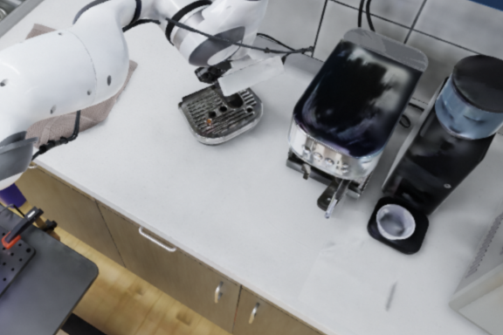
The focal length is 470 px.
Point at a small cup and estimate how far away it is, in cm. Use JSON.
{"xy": [400, 224], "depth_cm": 100.0}
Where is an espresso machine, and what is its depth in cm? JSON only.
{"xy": [336, 135], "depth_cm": 78.4}
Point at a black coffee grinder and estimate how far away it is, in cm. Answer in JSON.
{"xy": [439, 162], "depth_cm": 88.9}
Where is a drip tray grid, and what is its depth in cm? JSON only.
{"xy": [210, 133], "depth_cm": 110.6}
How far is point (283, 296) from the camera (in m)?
0.938
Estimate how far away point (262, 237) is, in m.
1.006
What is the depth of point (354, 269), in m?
0.966
